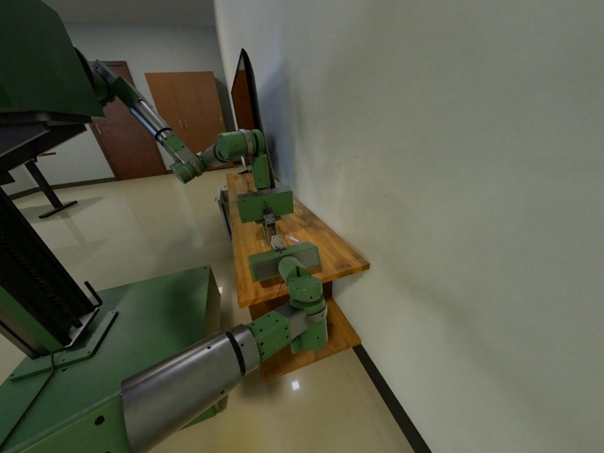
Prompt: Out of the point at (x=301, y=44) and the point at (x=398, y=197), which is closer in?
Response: the point at (x=398, y=197)

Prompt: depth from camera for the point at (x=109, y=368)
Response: approx. 51.2 cm

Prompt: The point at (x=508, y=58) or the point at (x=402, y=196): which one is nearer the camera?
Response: the point at (x=508, y=58)

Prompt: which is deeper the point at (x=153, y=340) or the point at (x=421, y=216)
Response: the point at (x=153, y=340)

